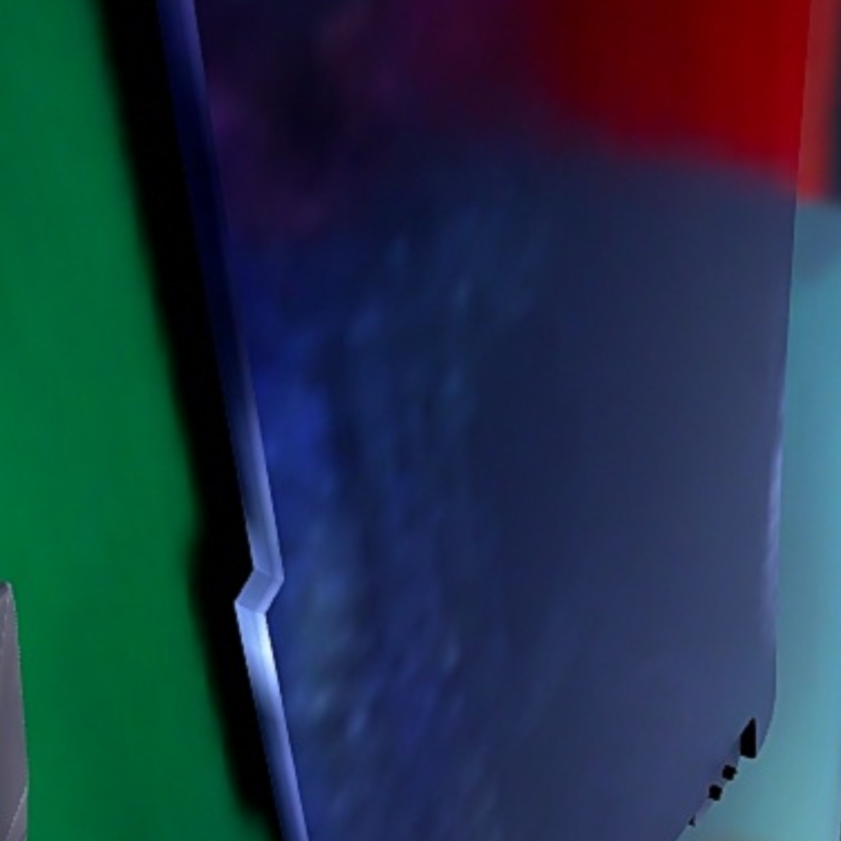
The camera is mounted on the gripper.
Is point (535, 173) right of the gripper or left of it?
Answer:
right
Question for the scene: gripper goes 0.43m ahead in its facing direction — is point (535, 173) still beyond it? Yes or no?
Answer:
no
